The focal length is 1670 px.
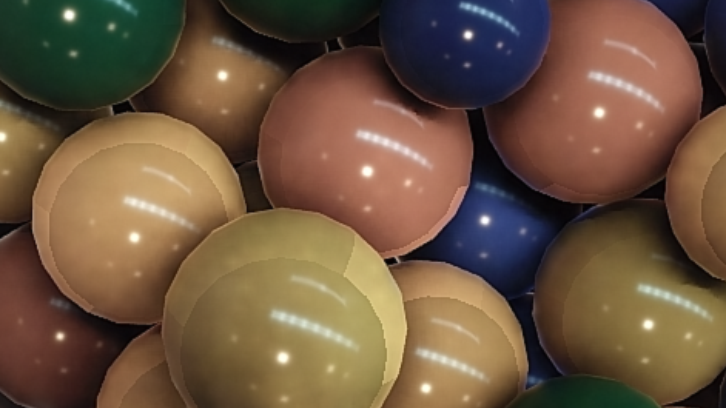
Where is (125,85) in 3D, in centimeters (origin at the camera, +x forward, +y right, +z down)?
(12.9, -1.8, -0.9)

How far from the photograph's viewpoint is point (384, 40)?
0.410 ft

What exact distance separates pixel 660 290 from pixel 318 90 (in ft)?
0.101

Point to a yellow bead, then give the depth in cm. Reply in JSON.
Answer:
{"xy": [247, 361], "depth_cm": 11.7}

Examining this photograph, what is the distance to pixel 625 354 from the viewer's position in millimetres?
133

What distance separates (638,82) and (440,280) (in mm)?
22

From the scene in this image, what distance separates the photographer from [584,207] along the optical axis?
0.160 metres

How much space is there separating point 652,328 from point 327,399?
29mm

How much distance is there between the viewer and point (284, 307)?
117 mm

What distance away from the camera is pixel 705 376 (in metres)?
0.136

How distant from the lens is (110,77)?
5.00 inches

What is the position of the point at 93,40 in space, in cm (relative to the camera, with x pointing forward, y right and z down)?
(12.4, -2.0, -1.2)

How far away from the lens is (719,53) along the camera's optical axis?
13.4 centimetres

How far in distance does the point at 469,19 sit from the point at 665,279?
28mm

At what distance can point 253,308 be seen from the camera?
117mm
